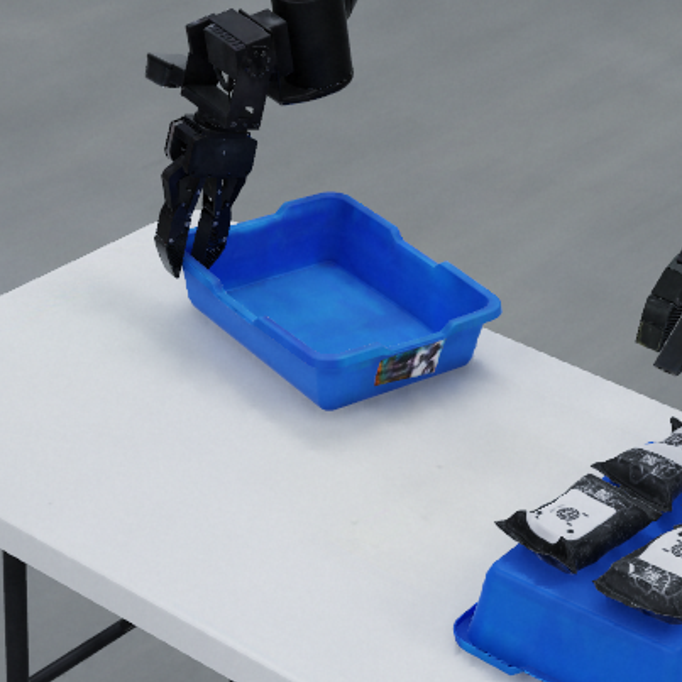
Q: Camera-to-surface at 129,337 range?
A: 2.37 m
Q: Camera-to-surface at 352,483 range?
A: 2.14 m
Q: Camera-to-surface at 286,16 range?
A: 2.27 m
